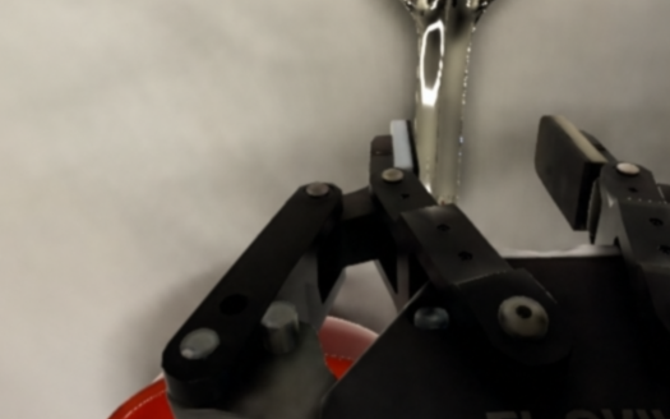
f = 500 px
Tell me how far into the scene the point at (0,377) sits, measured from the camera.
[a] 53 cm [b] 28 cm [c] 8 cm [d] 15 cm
[b] 28 cm
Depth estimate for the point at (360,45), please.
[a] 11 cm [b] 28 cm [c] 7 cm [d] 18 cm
[d] 18 cm
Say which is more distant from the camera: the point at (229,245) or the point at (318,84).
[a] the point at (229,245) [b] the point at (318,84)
[a] the point at (229,245)
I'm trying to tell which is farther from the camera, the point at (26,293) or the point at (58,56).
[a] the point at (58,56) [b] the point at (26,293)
[b] the point at (26,293)
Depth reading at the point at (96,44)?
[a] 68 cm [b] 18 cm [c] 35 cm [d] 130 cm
[b] 18 cm
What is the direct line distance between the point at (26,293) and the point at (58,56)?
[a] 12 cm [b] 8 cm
[a] 12 cm
